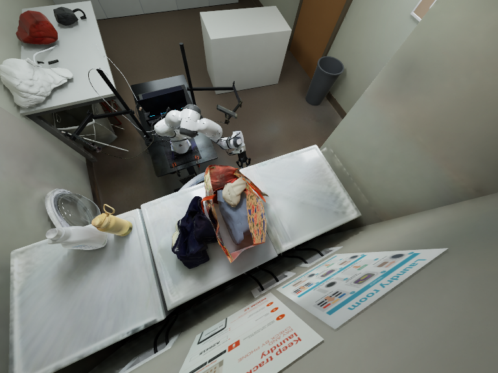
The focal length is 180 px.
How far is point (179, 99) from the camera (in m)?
1.76
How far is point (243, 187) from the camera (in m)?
1.06
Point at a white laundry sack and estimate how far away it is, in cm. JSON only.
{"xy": [17, 79], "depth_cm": 148.6}
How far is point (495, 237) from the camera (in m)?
0.45
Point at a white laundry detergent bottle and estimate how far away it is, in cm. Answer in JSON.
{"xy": [78, 236], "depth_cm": 89.4}
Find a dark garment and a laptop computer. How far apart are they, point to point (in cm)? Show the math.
Dark garment: at (206, 234), depth ≈ 97.8 cm
Laptop computer: at (174, 98), depth ≈ 171.5 cm
Gap across the image ≈ 118.0 cm
Depth gap = 171.5 - 97.8 = 73.7 cm
Straight-line distance = √(gap across the image² + depth gap²) = √(118.0² + 73.7²) = 139.1 cm
